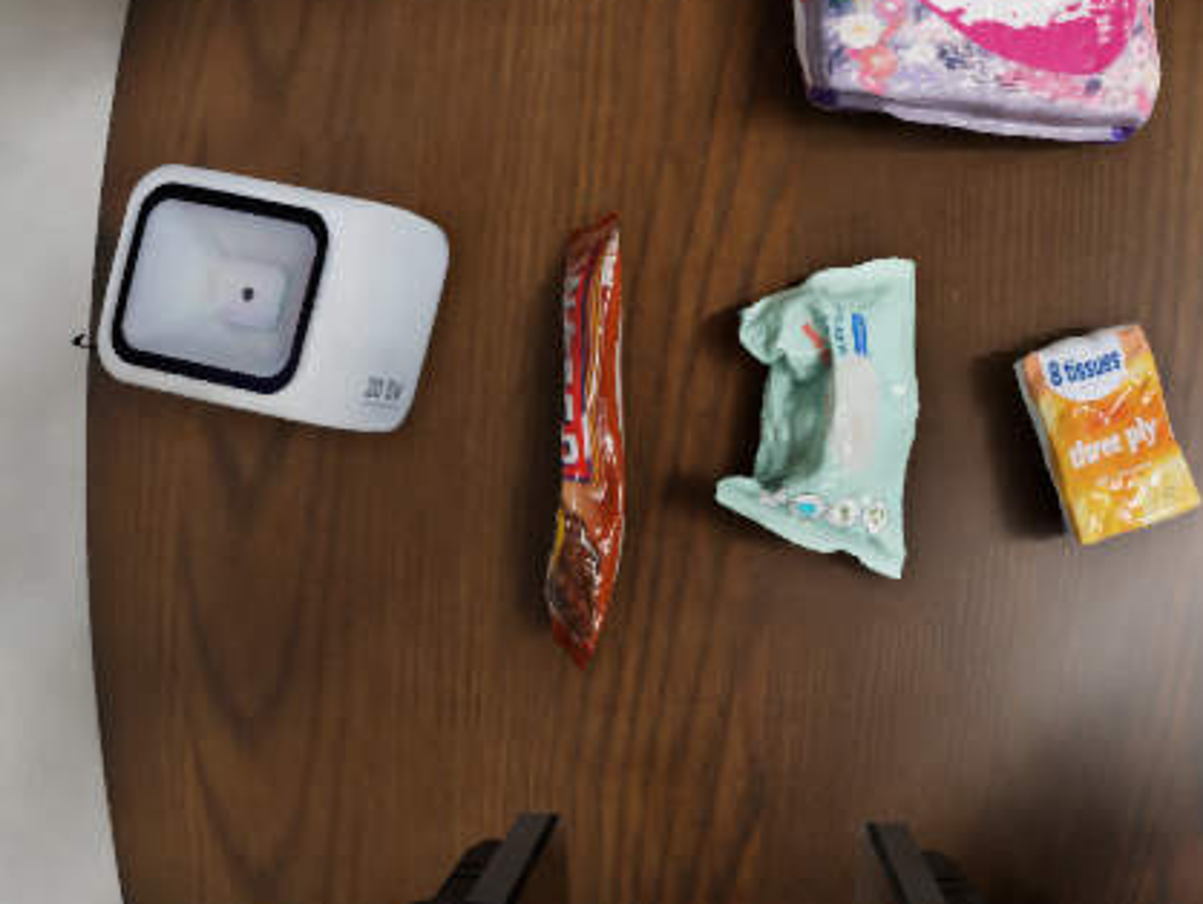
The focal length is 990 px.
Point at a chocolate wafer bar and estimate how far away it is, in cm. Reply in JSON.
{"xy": [594, 430], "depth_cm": 36.2}
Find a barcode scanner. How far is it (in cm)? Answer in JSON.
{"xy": [251, 306], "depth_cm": 36.8}
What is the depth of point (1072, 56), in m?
0.313
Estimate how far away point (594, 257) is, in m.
0.355
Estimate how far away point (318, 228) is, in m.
0.335
